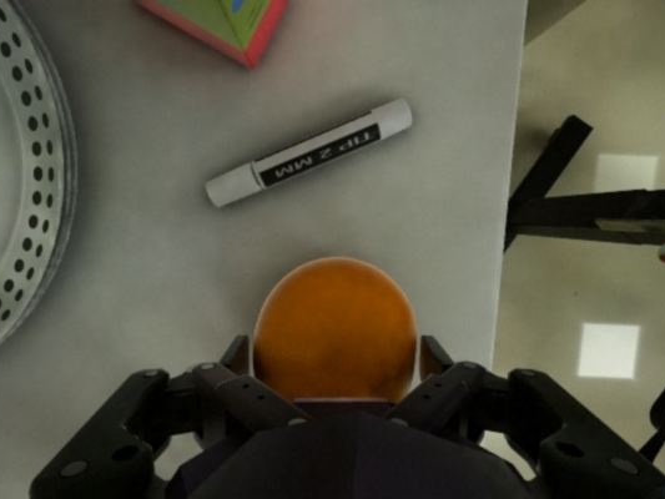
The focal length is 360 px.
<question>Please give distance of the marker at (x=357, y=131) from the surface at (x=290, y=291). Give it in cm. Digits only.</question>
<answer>9.6</answer>
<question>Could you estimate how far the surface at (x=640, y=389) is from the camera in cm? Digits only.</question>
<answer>115.3</answer>
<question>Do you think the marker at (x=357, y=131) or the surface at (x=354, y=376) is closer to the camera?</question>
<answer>surface at (x=354, y=376)</answer>
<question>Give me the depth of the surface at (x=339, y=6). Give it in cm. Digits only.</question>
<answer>20.4</answer>
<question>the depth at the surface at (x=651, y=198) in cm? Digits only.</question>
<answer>58.9</answer>
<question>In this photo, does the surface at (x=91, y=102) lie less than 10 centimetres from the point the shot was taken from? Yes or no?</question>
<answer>No.</answer>
